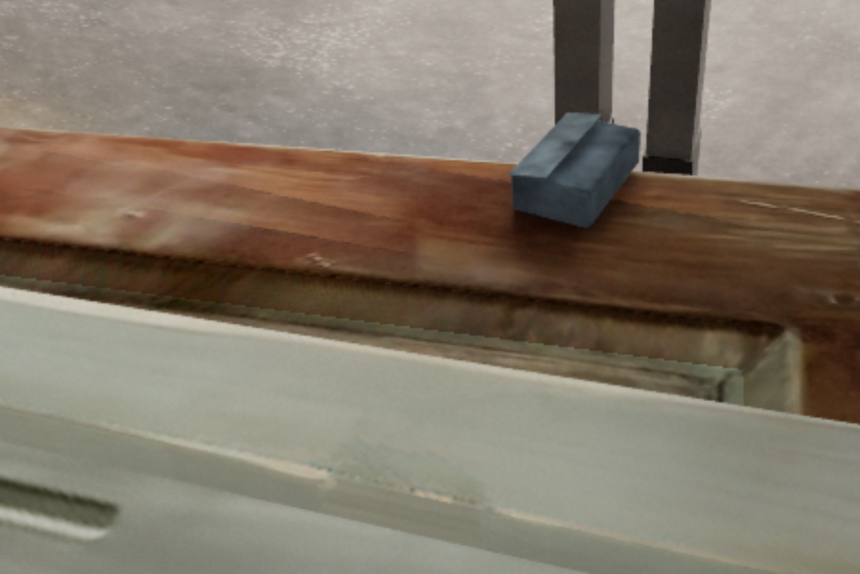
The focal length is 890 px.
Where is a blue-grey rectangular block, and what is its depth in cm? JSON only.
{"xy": [588, 174], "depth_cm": 52.2}
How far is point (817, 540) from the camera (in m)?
0.273
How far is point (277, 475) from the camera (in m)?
0.323
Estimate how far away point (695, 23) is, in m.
0.810
